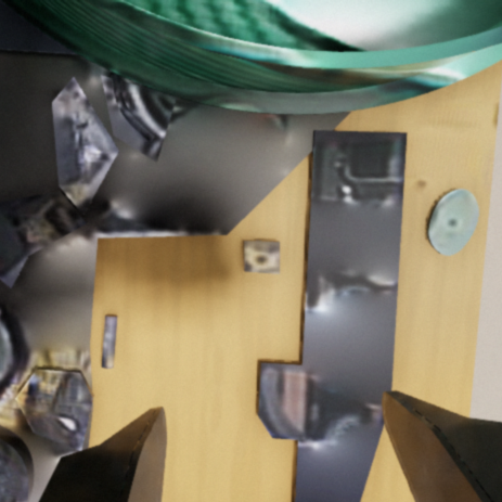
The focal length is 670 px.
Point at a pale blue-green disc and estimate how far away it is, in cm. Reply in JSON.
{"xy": [446, 223], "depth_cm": 22.1}
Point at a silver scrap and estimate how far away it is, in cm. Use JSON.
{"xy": [92, 163], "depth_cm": 20.3}
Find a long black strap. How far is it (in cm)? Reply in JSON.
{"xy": [309, 411], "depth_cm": 22.8}
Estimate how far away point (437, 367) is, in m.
0.23
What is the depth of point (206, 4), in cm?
19.6
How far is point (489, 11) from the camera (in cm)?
20.5
